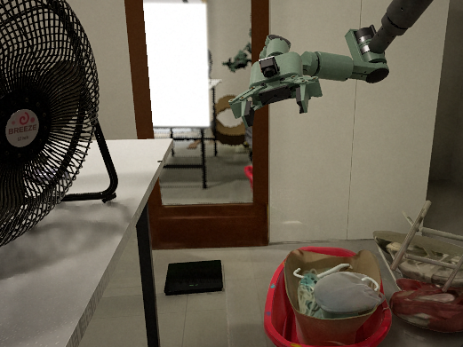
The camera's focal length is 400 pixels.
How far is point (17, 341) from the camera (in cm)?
30.5
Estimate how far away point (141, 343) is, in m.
1.50
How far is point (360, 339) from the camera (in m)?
1.52
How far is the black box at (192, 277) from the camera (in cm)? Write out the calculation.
Physical span ~ 26.2 cm
Endpoints: (166, 279), (222, 275)
Span in the image = sqrt((222 - 166)**2 + (279 - 275)**2) = 56 px
Distance = focal length * physical span / span in the image = 400 * 26.2 / 56 = 187.1 cm
